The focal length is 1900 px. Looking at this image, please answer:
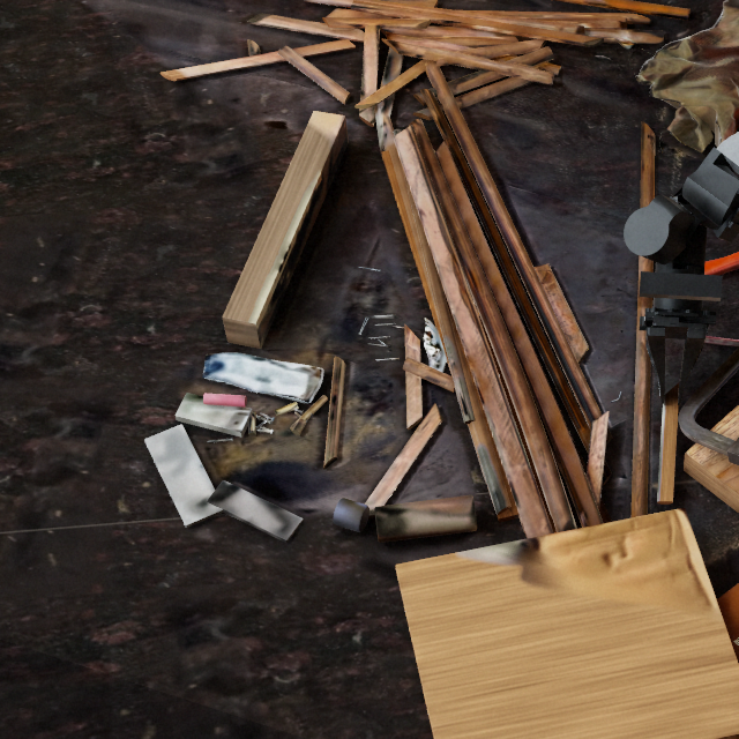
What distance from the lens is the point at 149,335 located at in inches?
94.77

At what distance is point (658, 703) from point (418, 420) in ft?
1.592

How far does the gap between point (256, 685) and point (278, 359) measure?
45.3 centimetres

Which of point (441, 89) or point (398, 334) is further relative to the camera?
point (441, 89)

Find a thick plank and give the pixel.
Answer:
(321, 133)

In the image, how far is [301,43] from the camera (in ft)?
8.904

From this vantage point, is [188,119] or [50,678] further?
[188,119]

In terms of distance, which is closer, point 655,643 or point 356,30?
point 655,643

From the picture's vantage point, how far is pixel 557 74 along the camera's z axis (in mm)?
2626

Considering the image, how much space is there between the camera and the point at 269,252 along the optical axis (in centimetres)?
240.7

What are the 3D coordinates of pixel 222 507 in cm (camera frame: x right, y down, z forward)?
(-17.3, 16.2, 222.9)

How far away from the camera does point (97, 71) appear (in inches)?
106.76

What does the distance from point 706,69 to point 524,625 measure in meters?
0.906

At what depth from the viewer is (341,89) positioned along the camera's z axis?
2.636 metres

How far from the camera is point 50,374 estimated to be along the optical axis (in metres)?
2.381

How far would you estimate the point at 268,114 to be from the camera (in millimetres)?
2631

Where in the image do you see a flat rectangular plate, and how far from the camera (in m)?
[222,497], 2.239 m

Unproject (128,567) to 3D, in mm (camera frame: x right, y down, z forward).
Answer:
(-278, 229, 2198)

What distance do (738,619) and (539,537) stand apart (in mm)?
233

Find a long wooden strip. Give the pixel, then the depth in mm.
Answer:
[413, 247], 2448 mm
